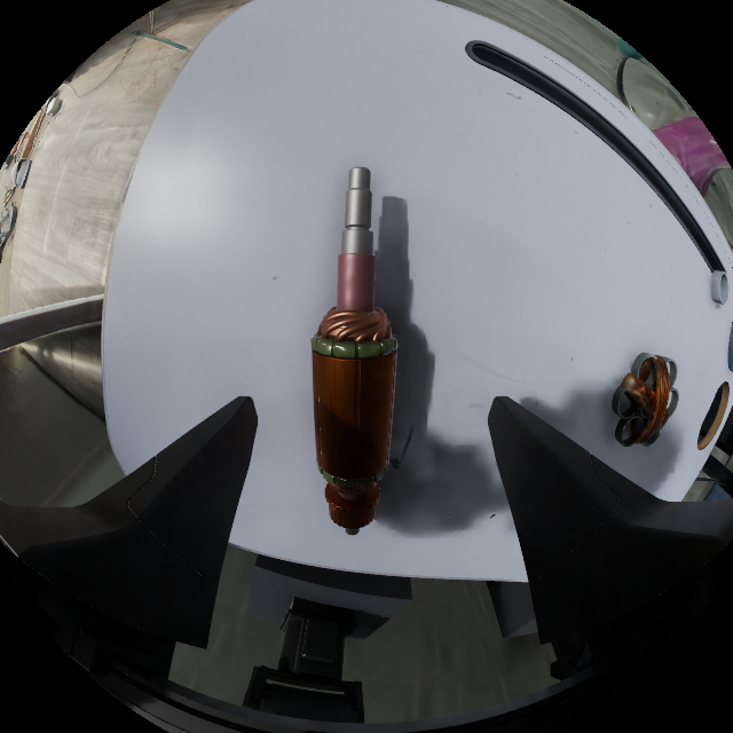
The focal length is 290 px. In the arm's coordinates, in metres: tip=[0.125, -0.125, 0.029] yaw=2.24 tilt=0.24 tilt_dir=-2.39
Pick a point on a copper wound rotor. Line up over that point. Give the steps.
Copper wound rotor: at (351, 441)
Going straight down, the gripper lands at: (373, 394)
Offset right in the image ≈ -0.008 m
Offset up in the image ≈ -0.018 m
Image right, in the arm's axes = (cos(yaw), sin(yaw)) = (cos(2.24), sin(2.24)) = (-0.620, 0.784)
Image up, in the arm's axes = (-sin(yaw), cos(yaw)) = (-0.784, -0.620)
Move = offset right * image right + offset up * image up = -0.008 * (-0.620, 0.784) + (-0.018) * (-0.784, -0.620) = (0.019, 0.005) m
New position = tip + move = (0.125, -0.125) + (0.019, 0.005) = (0.144, -0.120) m
Length of the move = sqrt(0.019^2 + 0.005^2) = 0.01965 m
Lined up to begin with (within 0.02 m)? 0.01965 < 0.02, so yes
